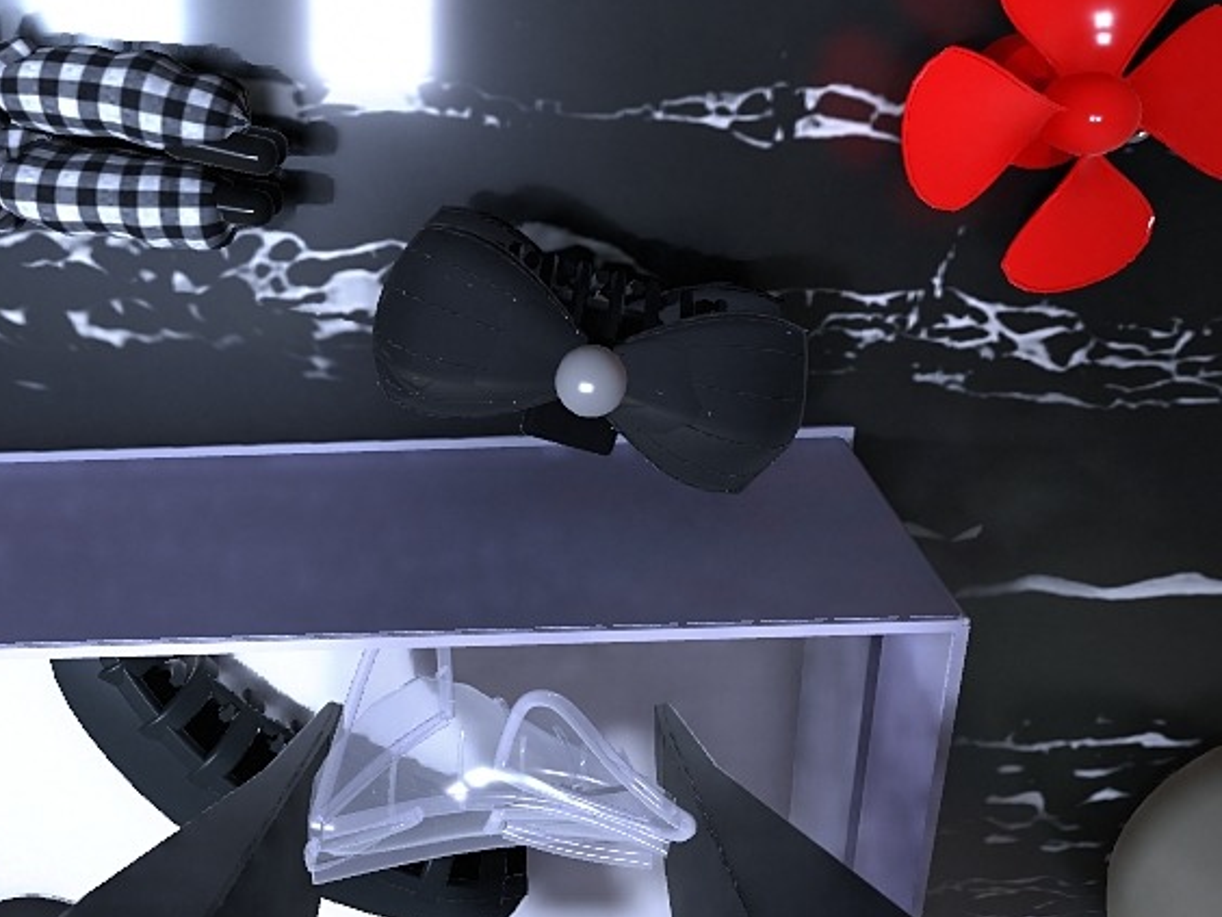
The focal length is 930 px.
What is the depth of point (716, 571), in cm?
14.8
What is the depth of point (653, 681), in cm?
20.8
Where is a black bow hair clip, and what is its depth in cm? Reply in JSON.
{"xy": [711, 347], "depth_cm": 14.5}
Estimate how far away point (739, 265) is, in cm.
17.8
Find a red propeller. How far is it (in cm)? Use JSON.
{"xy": [954, 109], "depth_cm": 14.4}
